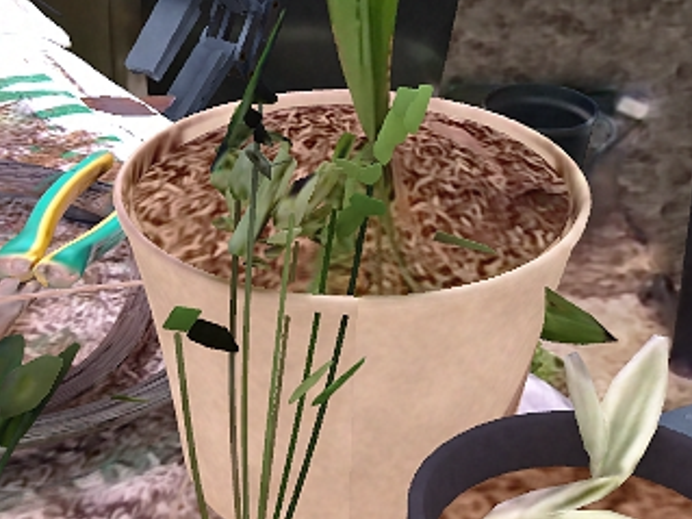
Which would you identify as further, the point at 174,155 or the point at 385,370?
the point at 174,155

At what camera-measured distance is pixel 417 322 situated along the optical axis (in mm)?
727

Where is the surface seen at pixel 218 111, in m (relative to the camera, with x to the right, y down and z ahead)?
(-0.056, -0.064, 0.858)

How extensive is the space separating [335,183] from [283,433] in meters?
0.104

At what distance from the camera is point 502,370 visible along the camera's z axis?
0.775 meters

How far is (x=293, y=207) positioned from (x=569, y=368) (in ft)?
0.384

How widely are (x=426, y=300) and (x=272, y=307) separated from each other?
0.057 metres

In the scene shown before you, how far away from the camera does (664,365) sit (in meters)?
0.748

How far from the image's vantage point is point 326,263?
2.392 ft

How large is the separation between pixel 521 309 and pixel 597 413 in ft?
0.187

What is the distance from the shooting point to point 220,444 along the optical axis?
792 mm

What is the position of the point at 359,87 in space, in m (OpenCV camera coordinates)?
(0.005, -0.070, 0.805)

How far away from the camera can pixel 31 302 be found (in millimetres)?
985

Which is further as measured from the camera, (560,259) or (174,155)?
(174,155)

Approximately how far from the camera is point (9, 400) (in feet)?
2.021

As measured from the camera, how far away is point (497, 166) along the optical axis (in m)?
0.820

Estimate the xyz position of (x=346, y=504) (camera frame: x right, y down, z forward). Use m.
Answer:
(0.000, 0.098, 0.786)

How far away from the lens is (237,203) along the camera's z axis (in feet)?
2.397

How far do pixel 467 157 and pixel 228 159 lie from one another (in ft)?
0.417
